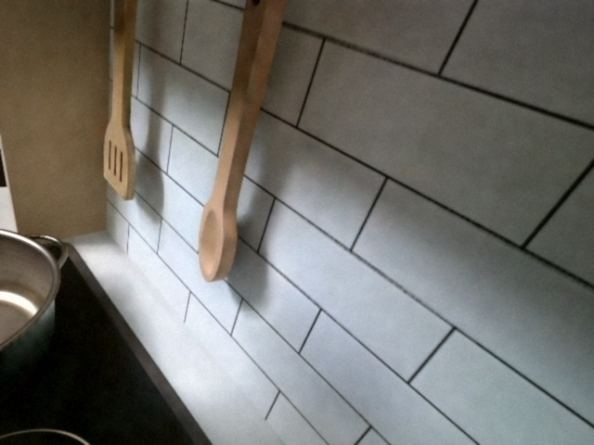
Weighing the wooden slotted spatula seen at (120,128) against the wooden spoon seen at (214,240) for camera distance, the nearer is the wooden spoon.
Along the camera's viewing axis, the spot at pixel (199,79) is 175 millimeters out.
Seen from the camera, the spot at pixel (371,77) lies at a depth of 113 millimeters.
